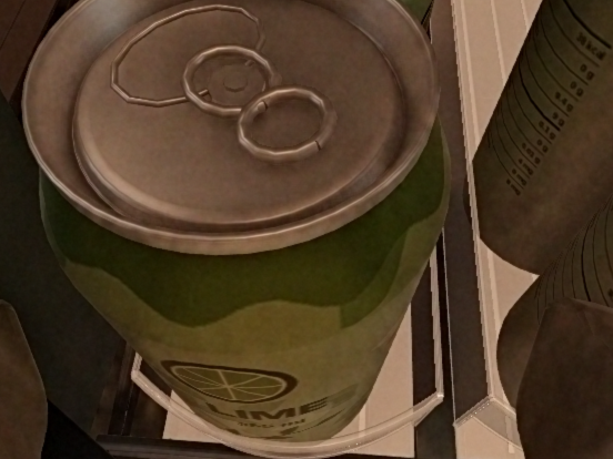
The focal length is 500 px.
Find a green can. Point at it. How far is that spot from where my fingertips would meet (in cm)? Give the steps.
Where the fingertips would meet: at (282, 331), depth ≈ 9.0 cm
Green can: at (161, 152), depth ≈ 6.4 cm
Ahead = object depth - fingertip depth = 6.4 - 9.0 = -2.6 cm
Right of the fingertips ≈ -1.4 cm
Down from the fingertips ≈ -2.6 cm
Total distance = √(ahead² + right² + down²) = √((-2.6)² + (-1.4)² + (-2.6)²) = 3.9 cm
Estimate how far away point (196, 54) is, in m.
0.069
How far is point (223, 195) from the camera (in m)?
0.061
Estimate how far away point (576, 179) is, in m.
0.137
